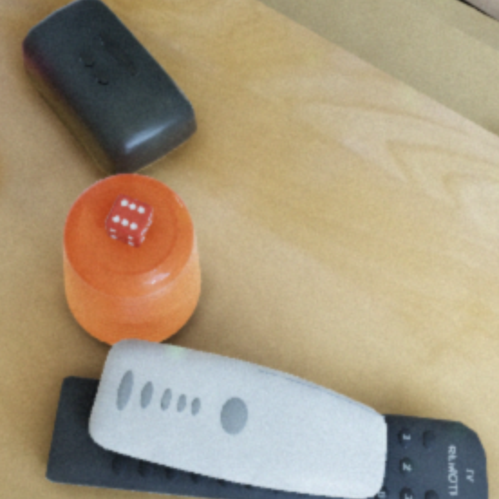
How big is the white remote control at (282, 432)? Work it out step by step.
Actual span: about 13.1 cm
Edges: (99, 386), (384, 458)
Apparent span = sqrt((384 - 99)^2 + (458 - 386)^2) = 294 px
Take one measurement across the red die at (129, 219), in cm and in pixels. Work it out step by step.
Actual span: about 1.8 cm
Edges: (120, 240), (138, 200)
Apparent span = sqrt((138 - 120)^2 + (240 - 200)^2) = 44 px
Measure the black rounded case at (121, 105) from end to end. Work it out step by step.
Actual span: about 10.6 cm
Edges: (48, 16), (163, 157)
Apparent span = sqrt((163 - 48)^2 + (157 - 16)^2) = 182 px
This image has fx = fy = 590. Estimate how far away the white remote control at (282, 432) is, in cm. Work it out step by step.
Depth = focal length * actual span / apparent span = 590 * 13.1 / 294 = 26.3 cm
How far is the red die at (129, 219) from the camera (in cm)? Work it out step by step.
Depth = focal length * actual span / apparent span = 590 * 1.8 / 44 = 24.1 cm
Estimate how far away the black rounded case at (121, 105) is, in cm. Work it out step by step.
Depth = focal length * actual span / apparent span = 590 * 10.6 / 182 = 34.4 cm
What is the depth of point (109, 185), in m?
0.260
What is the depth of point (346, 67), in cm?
39.5
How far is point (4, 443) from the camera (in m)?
0.299
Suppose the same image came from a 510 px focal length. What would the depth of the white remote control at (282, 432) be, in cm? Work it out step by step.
Depth = focal length * actual span / apparent span = 510 * 13.1 / 294 = 22.7 cm
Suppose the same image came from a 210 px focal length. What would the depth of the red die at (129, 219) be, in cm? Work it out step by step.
Depth = focal length * actual span / apparent span = 210 * 1.8 / 44 = 8.6 cm
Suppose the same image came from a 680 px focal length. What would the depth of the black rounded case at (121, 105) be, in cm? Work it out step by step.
Depth = focal length * actual span / apparent span = 680 * 10.6 / 182 = 39.6 cm
